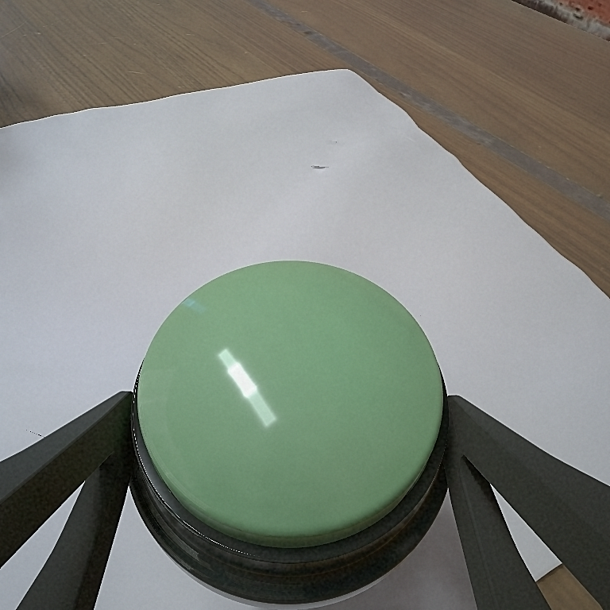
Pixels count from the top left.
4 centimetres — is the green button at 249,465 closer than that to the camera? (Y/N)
N
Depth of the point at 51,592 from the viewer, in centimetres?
The camera is 8.8 centimetres from the point at 51,592.
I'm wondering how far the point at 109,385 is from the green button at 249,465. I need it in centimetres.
Straight line: 15.3 centimetres.
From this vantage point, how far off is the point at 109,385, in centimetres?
Looks like 21.9 centimetres.
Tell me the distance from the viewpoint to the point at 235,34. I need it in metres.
0.467 metres.
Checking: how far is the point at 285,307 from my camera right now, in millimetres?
About 108 millimetres.
